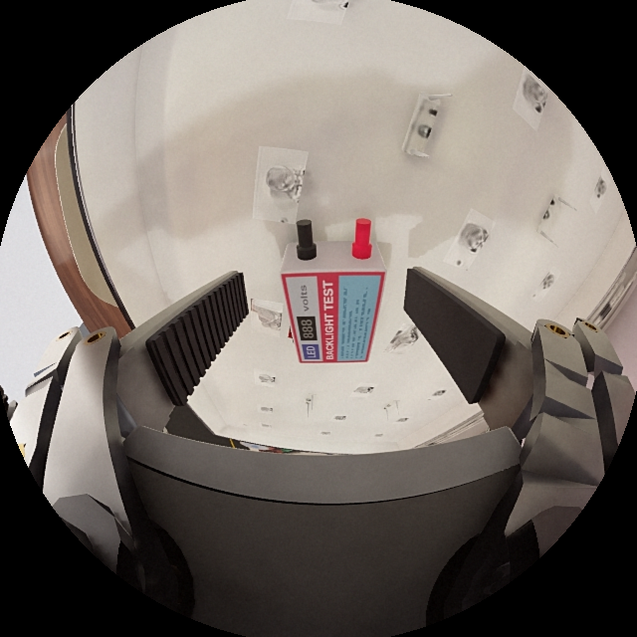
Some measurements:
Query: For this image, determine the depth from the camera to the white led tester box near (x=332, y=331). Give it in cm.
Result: 14.6 cm
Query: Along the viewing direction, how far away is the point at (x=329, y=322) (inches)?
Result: 5.5 in
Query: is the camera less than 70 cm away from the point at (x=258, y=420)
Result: yes
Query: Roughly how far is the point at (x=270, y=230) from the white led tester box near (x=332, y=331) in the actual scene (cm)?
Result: 7.6 cm
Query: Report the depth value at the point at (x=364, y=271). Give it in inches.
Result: 4.3 in
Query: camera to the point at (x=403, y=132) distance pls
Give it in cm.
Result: 8.1 cm
